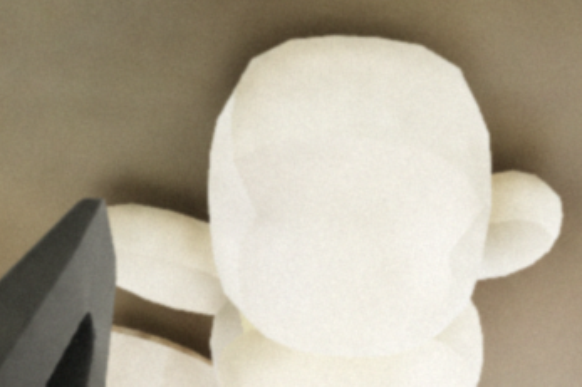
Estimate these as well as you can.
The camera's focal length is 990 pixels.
(1) sideways move needed to align with the surface at (x=225, y=354)? A rough figure will do. Say it as you would aloud.
Solution: left two centimetres
(2) What distance is the surface at (x=569, y=114) from the robot's fingertips? A rough figure will do. Say it as you would aloud.
Solution: four centimetres
(3) How much further along its pointing direction must the tool tip go to reach the level of the surface at (x=225, y=354)? A rough figure will do. Say it as you would aloud.
Solution: one centimetre
